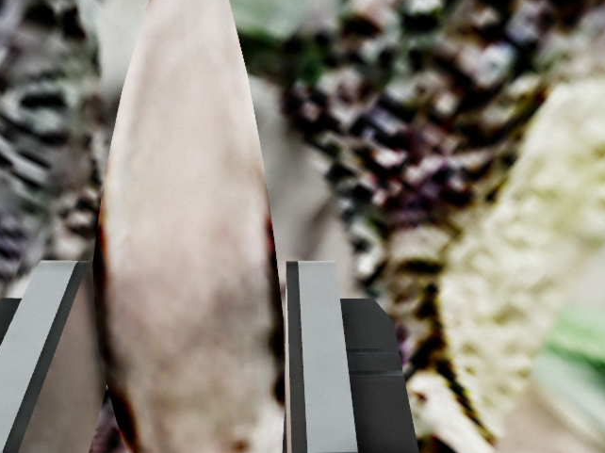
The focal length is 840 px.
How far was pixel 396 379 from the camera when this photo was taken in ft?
0.321

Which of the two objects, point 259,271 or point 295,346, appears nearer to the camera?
point 295,346

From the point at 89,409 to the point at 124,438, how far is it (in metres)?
0.016

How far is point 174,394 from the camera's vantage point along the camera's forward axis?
12.3cm

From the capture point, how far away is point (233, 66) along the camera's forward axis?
0.100m

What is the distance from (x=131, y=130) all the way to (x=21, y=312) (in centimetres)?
2.6

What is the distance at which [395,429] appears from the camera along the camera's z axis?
0.298ft

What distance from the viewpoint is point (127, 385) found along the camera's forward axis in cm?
12.0

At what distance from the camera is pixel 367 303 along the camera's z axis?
110 mm

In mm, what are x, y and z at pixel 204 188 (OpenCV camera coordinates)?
(-13, -5, 108)

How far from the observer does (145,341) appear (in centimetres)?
11.7

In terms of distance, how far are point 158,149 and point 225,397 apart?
0.043 m

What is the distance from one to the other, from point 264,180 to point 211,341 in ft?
0.085

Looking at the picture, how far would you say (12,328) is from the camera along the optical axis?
0.098 metres

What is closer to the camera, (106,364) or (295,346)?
(295,346)

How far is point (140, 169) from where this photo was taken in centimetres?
10.3

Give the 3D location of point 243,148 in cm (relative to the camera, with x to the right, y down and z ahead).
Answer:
(-0.8, -1.0, 10.7)

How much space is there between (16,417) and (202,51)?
0.046 metres

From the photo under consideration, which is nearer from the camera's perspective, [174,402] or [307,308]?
[307,308]

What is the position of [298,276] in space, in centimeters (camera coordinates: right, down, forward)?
(-0.1, 0.6, 10.8)

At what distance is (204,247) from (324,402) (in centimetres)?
3.2
